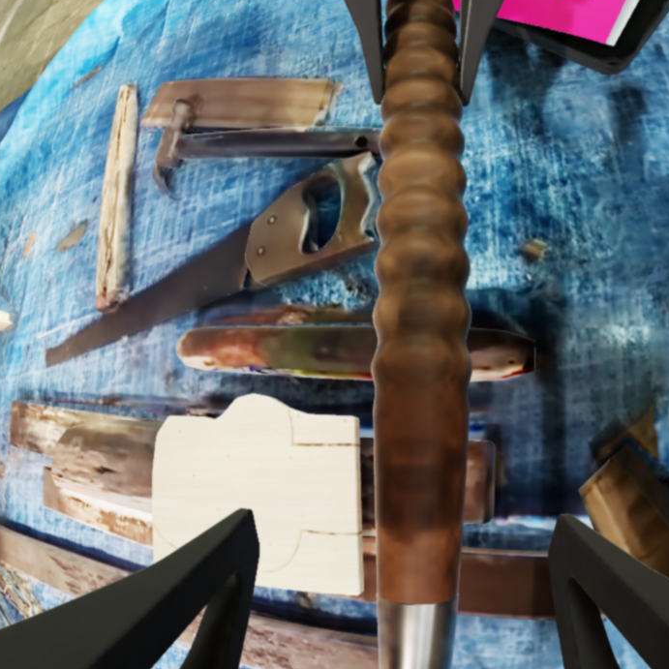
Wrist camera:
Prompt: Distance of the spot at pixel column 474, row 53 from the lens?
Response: Maybe 172mm.

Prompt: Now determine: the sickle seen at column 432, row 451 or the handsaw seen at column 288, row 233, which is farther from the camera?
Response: Farther: the handsaw

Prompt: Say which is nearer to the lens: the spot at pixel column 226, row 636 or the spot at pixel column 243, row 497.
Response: The spot at pixel column 226, row 636 is the nearer one.

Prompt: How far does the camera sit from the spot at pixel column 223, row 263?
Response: Approximately 474mm.

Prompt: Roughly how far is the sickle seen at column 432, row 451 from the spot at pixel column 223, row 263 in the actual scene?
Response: ~376mm

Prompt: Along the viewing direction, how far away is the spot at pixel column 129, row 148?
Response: The camera is 590mm from the spot at pixel column 129, row 148.

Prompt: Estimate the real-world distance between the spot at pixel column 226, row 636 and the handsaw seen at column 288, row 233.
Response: Best guess: 382mm.

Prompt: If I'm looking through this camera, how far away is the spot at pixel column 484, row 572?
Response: 308mm or so.

